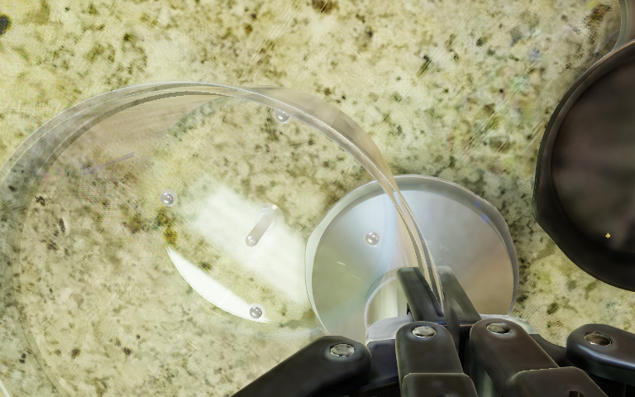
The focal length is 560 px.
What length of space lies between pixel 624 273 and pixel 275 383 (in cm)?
32.0

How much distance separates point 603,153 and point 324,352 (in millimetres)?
305

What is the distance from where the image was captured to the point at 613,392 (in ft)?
0.362

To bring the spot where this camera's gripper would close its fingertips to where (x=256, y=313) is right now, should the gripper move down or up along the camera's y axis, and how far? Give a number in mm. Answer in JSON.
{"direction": "down", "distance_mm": 25}

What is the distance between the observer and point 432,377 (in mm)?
96

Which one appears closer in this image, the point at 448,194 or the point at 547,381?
the point at 547,381

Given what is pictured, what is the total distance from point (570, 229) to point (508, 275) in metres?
0.059

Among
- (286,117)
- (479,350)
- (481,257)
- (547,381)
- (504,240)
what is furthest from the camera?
(504,240)

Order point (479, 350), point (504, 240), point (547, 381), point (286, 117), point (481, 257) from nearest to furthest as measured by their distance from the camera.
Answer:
point (547, 381) < point (479, 350) < point (286, 117) < point (481, 257) < point (504, 240)

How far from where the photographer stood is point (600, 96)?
0.344 m

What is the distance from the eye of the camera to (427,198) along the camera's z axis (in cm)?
33.2

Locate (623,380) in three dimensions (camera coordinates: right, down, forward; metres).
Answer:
(0.058, 0.035, 0.107)

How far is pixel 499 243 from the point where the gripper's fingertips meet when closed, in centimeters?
18.7

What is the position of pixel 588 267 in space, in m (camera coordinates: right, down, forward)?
(0.167, 0.043, 0.345)

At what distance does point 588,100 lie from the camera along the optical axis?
345 mm

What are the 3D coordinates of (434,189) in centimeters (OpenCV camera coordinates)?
(7.1, -0.5, 33.9)

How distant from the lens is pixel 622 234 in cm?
36.4

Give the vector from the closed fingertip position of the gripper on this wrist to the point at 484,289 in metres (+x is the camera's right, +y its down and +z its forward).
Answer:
(0.066, 0.024, 0.161)

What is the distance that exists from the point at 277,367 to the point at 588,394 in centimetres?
5.5

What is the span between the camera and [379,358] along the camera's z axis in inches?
4.79

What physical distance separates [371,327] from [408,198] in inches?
8.07

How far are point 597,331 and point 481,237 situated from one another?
217mm

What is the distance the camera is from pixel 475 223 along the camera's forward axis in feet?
1.087

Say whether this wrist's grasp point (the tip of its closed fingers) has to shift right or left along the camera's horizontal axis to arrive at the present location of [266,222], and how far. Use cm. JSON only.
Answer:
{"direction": "left", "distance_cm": 5.3}

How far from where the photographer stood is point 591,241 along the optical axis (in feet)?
1.200

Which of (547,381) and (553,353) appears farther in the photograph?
(553,353)
